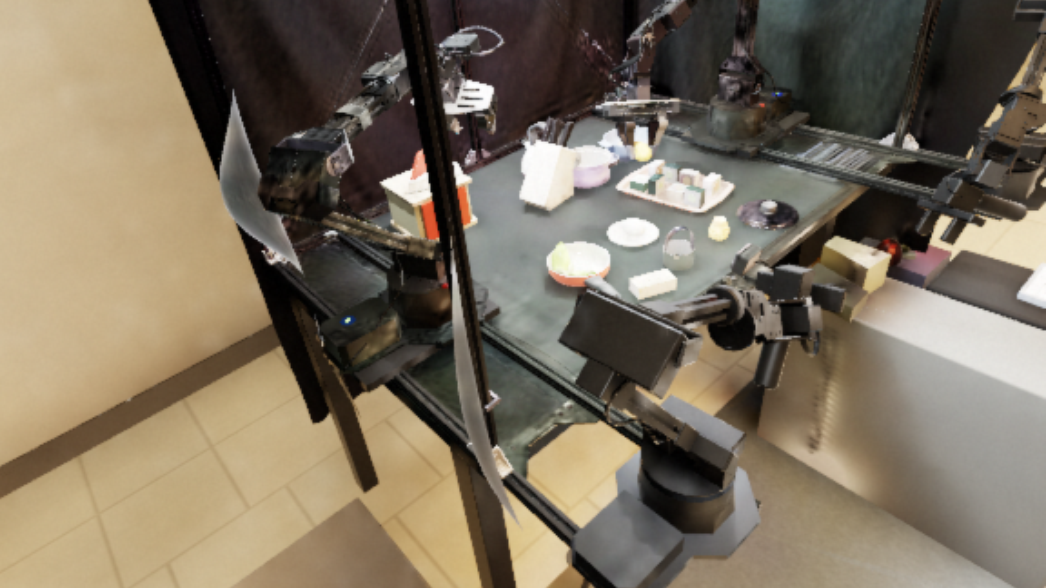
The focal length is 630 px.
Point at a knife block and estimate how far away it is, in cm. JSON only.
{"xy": [540, 182], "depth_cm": 137.7}
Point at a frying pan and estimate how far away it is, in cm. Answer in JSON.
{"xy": [582, 256], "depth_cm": 121.5}
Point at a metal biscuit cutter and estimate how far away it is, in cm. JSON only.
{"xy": [672, 245], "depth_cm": 118.3}
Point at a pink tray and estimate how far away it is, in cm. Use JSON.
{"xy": [727, 186], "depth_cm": 136.5}
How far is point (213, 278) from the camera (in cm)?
211.3
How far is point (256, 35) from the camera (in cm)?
119.0
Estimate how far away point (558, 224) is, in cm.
134.5
